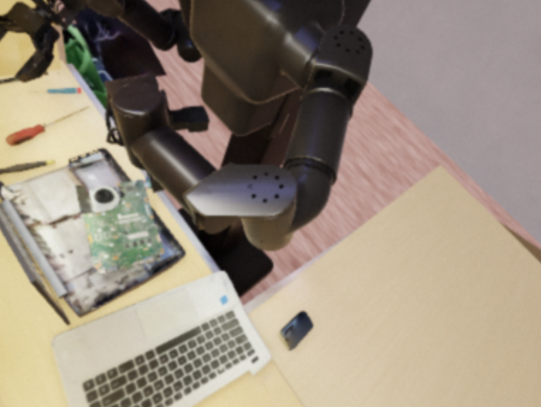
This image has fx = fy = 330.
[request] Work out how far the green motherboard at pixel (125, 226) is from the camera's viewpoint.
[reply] Around 72.9 cm
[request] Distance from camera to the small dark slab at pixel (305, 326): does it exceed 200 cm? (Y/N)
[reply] N
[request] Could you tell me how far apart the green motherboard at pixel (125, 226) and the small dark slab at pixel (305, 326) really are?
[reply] Around 46.4 cm
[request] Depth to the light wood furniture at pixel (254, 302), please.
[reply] Around 78.5 cm
